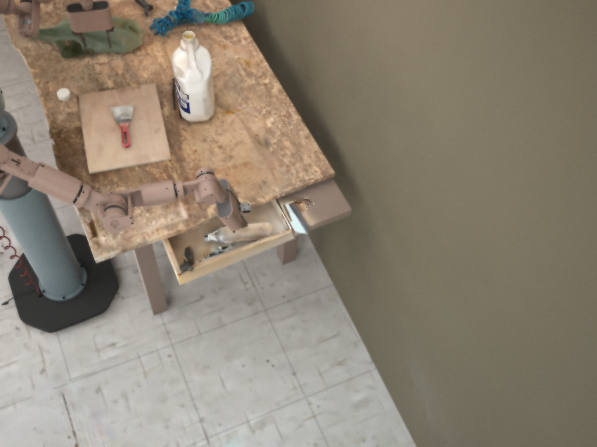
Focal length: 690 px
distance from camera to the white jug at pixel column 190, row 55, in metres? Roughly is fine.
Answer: 2.3 m.
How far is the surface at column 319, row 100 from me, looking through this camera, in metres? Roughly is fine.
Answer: 2.6 m.
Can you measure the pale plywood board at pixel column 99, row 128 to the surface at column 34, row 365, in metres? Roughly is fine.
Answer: 1.1 m.
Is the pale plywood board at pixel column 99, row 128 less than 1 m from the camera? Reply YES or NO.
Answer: NO.
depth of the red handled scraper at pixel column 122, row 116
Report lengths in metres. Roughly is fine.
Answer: 2.5 m.
